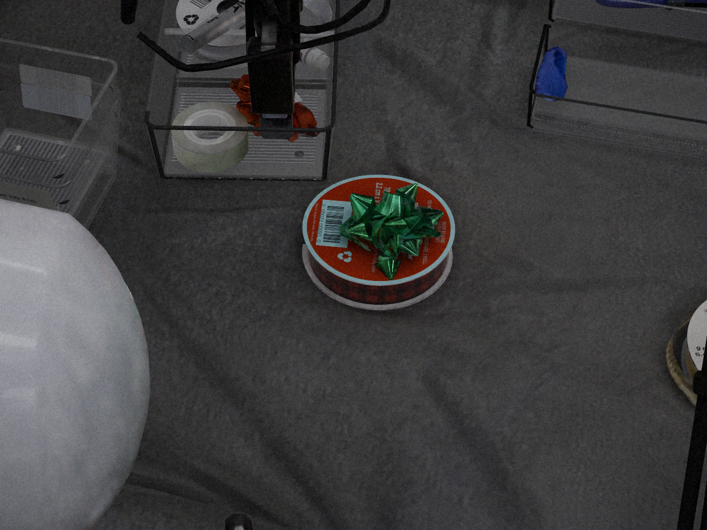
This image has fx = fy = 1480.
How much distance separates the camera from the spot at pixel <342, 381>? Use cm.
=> approximately 91.2 cm
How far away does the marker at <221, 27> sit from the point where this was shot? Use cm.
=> approximately 105.2 cm
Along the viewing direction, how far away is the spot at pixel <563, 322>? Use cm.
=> approximately 94.6 cm
